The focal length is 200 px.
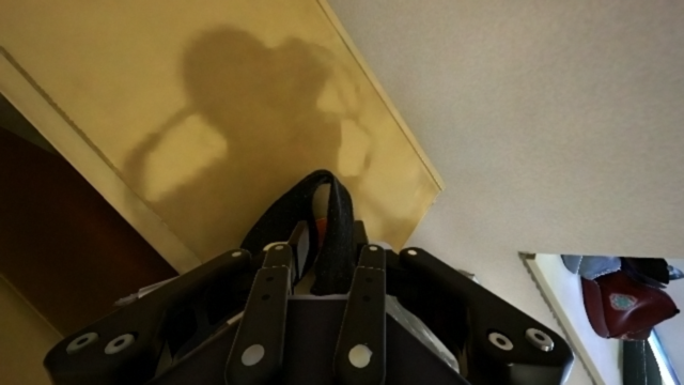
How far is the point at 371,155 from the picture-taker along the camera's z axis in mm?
335

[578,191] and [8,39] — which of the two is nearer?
[8,39]

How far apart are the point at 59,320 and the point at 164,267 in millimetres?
392

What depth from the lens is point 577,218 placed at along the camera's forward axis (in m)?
0.371

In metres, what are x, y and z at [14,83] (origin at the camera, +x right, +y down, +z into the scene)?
(-0.252, -0.084, 0.158)

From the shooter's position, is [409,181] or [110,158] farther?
[409,181]

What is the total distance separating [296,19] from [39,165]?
0.475m

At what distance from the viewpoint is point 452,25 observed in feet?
1.122

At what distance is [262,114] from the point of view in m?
0.257

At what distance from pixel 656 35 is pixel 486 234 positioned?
15.71 inches

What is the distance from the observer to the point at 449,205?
54.1 centimetres

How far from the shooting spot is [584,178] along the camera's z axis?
0.336m

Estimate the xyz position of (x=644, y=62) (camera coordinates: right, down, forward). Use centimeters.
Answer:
(36.2, -15.5, 24.5)

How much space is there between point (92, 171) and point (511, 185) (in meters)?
0.601

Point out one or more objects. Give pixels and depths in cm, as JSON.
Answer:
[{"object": "dark red cap", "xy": [613, 317], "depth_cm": 54.2}]

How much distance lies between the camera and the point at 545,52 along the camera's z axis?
0.957ft

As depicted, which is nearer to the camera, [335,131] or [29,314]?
[29,314]

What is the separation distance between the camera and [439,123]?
1.453 ft
